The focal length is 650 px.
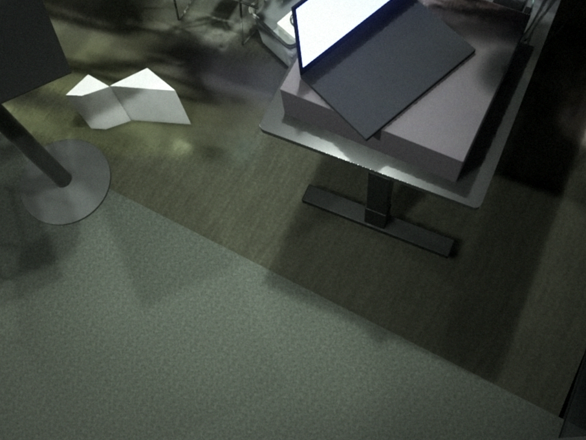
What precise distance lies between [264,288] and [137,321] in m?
0.491

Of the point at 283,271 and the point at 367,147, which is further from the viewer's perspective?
the point at 283,271

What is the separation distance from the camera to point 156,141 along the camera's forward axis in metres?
2.690

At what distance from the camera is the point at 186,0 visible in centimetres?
292.0

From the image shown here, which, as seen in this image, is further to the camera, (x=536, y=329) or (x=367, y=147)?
(x=536, y=329)

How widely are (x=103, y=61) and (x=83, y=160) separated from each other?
485mm

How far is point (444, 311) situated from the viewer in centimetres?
235.9

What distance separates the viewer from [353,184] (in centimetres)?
255.6

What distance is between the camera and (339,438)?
2238 mm

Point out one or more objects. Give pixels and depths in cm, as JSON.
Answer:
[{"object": "folded sheet", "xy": [160, 99], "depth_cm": 253.5}, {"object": "laptop", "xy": [367, 77], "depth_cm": 157.0}]

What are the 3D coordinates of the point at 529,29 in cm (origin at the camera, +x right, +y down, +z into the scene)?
(62.5, -50.3, 173.1)

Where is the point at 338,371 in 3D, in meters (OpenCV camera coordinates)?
(0.163, 0.542, 2.315)

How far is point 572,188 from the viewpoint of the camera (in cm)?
248.1

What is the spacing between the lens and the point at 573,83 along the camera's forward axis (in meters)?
2.631

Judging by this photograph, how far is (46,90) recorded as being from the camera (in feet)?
9.240

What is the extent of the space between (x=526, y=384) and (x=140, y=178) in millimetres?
1654

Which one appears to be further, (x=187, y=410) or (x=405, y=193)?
(x=405, y=193)

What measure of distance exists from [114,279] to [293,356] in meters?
0.754
